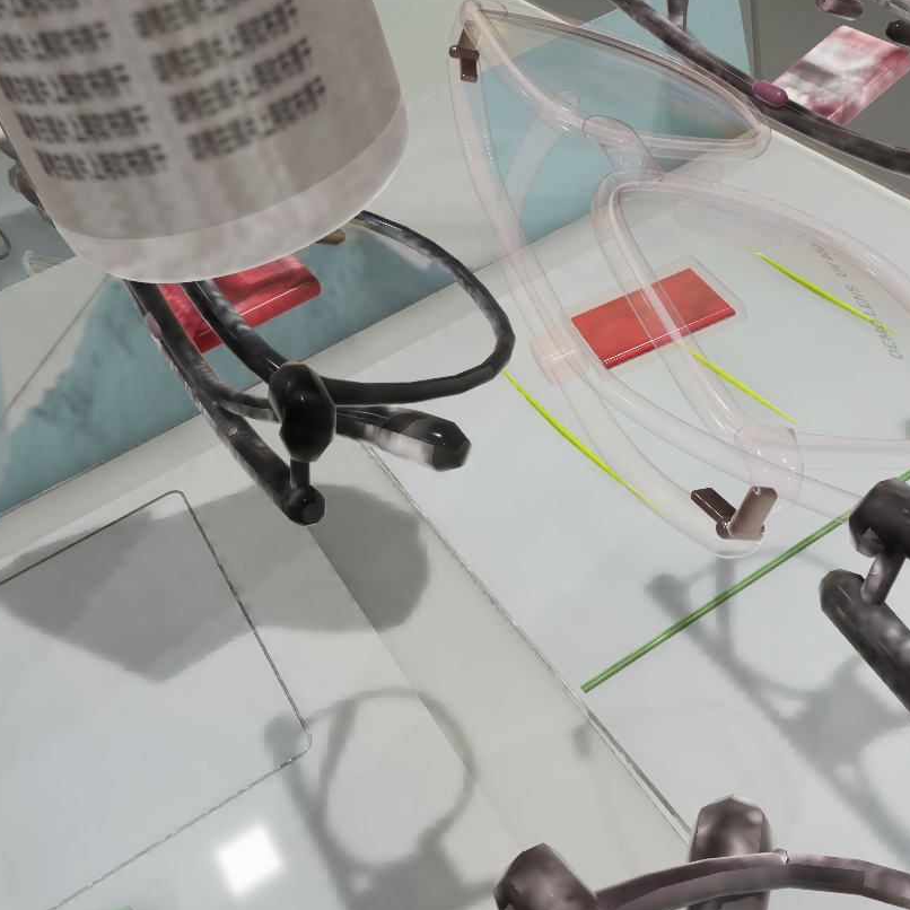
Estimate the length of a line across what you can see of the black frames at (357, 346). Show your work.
Actual span ~ 4.9 cm
Edges: (198, 409), (491, 294)
Apparent span = sqrt((491 - 198)**2 + (409 - 294)**2) = 315 px
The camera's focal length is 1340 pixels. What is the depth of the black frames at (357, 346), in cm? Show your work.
Depth = focal length * actual span / apparent span = 1340 * 4.9 / 315 = 20.8 cm
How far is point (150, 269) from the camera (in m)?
0.11
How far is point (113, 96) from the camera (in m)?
0.10
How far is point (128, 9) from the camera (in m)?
0.10
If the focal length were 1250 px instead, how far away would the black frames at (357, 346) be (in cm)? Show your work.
Depth = focal length * actual span / apparent span = 1250 * 4.9 / 315 = 19.4 cm
